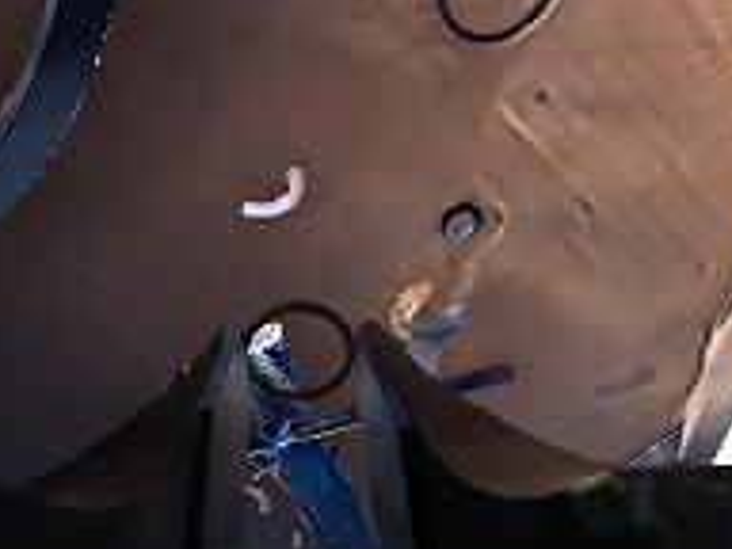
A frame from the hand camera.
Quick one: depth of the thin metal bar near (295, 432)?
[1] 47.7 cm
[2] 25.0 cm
2

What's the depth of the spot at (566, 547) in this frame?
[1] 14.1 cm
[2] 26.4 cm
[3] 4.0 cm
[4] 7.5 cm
3

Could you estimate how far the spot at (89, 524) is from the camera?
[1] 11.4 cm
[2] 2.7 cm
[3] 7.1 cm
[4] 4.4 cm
4

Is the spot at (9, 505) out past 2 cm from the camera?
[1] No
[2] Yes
2

